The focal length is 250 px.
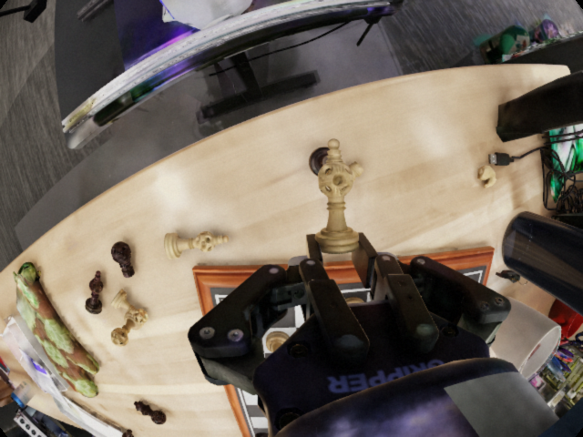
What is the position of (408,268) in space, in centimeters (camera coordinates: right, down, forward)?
(6.3, 2.7, 12.1)

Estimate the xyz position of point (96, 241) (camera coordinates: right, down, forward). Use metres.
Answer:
(-0.258, 0.031, 0.254)

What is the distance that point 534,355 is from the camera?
206 millimetres

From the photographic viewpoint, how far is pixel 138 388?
320 mm

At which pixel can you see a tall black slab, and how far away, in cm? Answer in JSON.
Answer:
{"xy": [533, 118], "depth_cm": 16.0}

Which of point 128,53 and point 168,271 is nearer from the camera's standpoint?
point 168,271

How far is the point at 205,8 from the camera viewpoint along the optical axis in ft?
0.798

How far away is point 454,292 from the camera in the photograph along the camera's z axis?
103 mm

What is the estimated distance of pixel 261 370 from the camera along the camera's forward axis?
6.4 centimetres

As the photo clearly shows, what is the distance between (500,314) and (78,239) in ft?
1.391

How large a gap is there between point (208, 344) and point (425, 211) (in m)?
0.259

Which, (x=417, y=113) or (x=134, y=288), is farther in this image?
(x=134, y=288)

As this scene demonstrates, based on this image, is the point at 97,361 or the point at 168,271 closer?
the point at 168,271

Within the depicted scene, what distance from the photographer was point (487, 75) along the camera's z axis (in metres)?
0.211

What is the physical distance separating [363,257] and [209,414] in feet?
1.409

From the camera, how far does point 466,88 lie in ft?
0.713

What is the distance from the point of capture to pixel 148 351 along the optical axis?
295 millimetres

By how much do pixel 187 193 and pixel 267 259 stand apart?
111 mm
